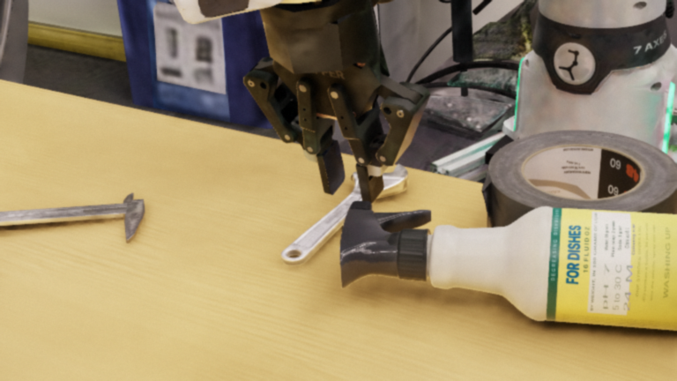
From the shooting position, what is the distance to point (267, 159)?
88.0 cm

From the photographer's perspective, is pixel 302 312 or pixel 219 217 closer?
pixel 302 312

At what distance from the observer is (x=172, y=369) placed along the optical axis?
641 mm

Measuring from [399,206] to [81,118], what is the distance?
1.107 feet

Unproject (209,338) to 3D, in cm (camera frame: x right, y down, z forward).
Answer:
(-8.0, 9.1, 66.6)

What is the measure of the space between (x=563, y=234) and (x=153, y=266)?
11.23 inches

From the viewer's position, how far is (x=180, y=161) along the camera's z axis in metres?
0.884

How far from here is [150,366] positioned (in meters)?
0.644

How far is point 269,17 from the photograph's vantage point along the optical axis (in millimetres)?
671

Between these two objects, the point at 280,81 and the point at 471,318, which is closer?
the point at 471,318

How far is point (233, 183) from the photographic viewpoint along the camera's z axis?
0.846 m

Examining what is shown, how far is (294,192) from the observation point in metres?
0.826

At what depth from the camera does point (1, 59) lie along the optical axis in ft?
3.593

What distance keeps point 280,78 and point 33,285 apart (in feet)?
0.723

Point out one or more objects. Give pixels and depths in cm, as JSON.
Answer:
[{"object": "silver adjustable wrench", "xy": [314, 235], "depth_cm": 75.6}, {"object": "silver caliper", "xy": [130, 213], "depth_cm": 80.2}, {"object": "spray bottle", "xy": [575, 268], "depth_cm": 61.7}]

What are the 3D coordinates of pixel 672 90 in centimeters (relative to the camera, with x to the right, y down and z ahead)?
(29.4, -8.8, 94.9)

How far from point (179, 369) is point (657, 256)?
285mm

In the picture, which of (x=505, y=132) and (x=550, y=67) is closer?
(x=550, y=67)
